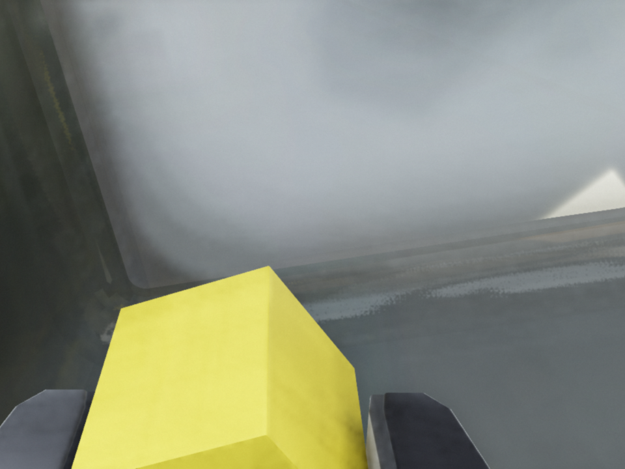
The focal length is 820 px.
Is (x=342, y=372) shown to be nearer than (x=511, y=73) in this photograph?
Yes

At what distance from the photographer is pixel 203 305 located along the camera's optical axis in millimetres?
123

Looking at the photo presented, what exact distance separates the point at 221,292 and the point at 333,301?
0.287 ft

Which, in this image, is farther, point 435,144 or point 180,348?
point 435,144

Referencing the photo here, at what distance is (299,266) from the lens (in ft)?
0.687

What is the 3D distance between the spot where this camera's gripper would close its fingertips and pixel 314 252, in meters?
0.088

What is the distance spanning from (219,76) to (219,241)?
4.3 cm

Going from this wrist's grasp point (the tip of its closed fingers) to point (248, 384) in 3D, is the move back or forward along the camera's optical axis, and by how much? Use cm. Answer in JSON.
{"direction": "back", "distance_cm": 2.3}

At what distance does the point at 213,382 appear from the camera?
10.5 cm

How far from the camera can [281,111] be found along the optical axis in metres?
0.189

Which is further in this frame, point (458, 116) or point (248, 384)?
point (458, 116)

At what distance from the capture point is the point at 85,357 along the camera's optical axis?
204 mm

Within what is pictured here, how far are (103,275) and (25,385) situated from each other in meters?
0.035

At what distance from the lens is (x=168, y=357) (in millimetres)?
114

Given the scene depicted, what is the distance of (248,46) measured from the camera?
0.181m

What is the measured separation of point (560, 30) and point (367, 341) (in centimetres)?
8.5

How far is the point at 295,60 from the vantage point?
0.602 ft

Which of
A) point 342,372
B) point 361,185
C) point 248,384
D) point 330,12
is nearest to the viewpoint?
point 248,384

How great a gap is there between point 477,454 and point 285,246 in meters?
0.106

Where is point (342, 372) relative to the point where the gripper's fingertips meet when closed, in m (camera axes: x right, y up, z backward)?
(0.016, 0.010, -0.006)

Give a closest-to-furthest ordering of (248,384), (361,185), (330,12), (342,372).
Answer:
1. (248,384)
2. (342,372)
3. (330,12)
4. (361,185)

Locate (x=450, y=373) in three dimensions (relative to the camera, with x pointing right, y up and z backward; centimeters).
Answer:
(3.2, -3.3, -19.4)

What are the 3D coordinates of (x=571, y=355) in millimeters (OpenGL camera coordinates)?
(60, -28, -193)

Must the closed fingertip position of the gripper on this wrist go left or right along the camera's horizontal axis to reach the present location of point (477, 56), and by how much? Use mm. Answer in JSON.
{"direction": "right", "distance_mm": 48}

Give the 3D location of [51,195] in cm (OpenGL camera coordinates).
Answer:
(-6.2, 0.9, -19.2)

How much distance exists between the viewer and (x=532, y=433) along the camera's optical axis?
0.590 feet

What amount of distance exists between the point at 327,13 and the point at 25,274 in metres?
0.090
